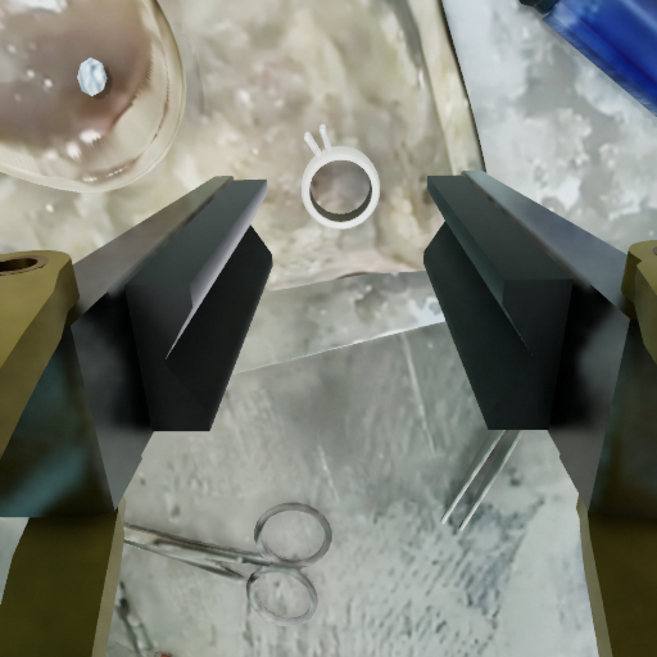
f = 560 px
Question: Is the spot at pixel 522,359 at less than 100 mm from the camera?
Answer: yes

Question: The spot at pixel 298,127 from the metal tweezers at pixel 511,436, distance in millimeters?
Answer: 139

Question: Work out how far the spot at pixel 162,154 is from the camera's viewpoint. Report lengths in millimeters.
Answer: 154

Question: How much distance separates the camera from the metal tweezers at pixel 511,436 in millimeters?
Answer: 217

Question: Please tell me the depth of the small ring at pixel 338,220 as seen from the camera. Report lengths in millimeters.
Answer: 166

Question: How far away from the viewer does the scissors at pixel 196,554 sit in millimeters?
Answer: 238

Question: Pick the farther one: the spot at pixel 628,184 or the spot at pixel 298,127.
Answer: spot at pixel 628,184

